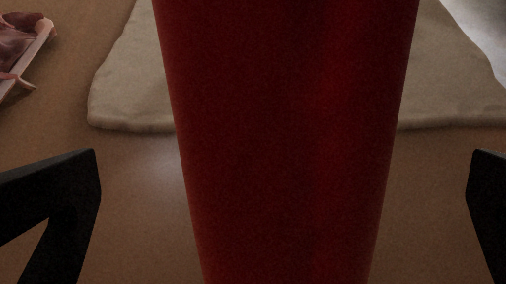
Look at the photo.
[INFO] required lateral move for the surface at (x=101, y=99): left
[INFO] the surface at (x=101, y=99) approach depth from the gripper tips: 9.7 inches
